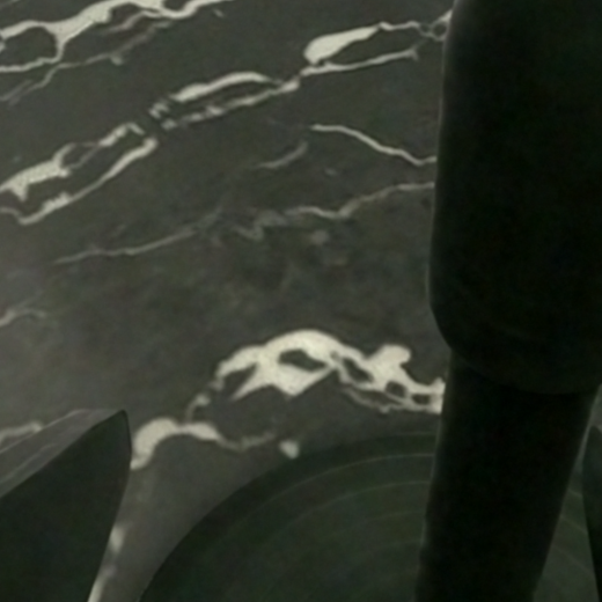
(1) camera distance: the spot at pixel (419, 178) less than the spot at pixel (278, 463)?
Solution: No
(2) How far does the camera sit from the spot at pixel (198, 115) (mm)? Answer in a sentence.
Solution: The camera is 305 mm from the spot at pixel (198, 115).
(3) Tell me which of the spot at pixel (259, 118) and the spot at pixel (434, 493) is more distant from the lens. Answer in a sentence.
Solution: The more distant is the spot at pixel (259, 118).
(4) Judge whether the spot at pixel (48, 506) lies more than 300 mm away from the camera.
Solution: No
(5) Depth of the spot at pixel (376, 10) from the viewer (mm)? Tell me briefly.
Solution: About 341 mm.
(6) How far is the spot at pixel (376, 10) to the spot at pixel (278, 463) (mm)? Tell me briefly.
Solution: roughly 173 mm
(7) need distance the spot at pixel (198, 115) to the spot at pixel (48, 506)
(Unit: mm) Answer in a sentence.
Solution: That's roughly 196 mm.
